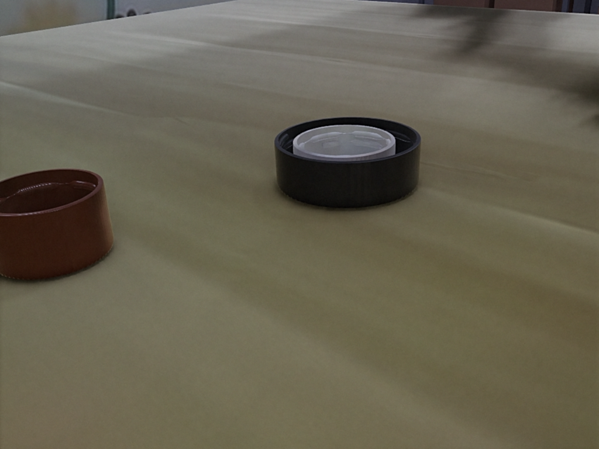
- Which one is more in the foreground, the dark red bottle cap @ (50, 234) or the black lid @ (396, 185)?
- the dark red bottle cap
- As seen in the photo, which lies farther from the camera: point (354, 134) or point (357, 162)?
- point (354, 134)
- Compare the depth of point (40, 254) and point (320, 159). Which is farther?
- point (320, 159)
